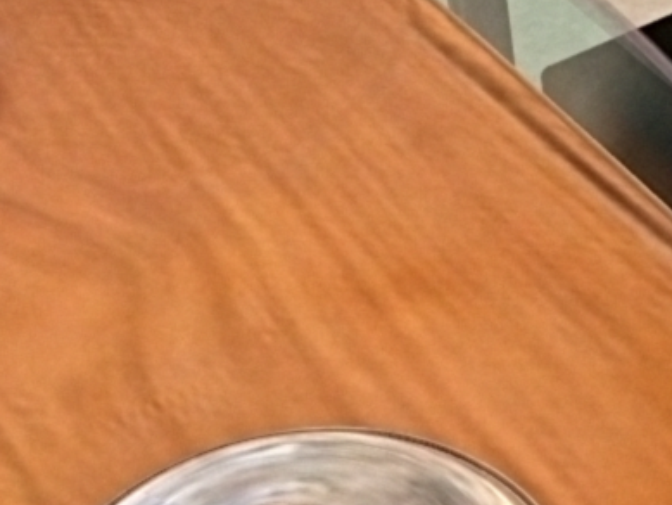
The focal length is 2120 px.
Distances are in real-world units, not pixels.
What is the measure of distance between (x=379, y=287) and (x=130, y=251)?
0.177ft

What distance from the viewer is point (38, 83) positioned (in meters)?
0.477

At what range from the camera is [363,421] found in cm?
37.5

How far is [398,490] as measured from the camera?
1.128ft

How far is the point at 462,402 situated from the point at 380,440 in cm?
2.2

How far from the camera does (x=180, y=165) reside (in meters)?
0.444

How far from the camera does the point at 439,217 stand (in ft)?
1.368

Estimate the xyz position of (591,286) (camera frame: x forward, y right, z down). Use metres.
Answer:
(0.394, 0.047, 0.006)

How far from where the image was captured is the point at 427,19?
0.472 meters

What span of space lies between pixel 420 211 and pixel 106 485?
8.8cm

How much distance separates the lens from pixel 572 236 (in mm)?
406

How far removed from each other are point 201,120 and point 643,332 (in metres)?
0.120

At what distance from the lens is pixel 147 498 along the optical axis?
13.94 inches

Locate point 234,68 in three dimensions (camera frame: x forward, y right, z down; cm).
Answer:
(46.9, -2.2, -4.0)

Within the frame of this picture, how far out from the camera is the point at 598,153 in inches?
16.73

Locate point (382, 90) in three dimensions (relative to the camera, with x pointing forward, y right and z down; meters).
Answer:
(0.454, 0.010, -0.034)

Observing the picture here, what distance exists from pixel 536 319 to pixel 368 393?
0.034 metres
